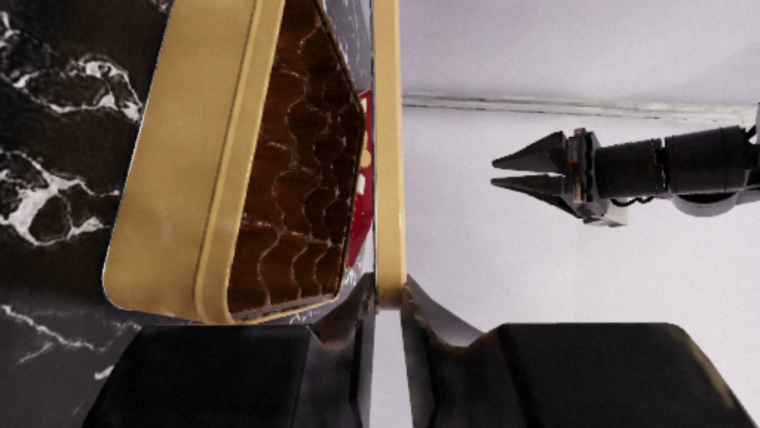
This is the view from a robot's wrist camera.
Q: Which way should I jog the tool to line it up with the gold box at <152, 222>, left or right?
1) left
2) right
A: 1) left
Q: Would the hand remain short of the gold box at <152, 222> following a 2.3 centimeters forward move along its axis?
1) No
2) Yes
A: 1) No
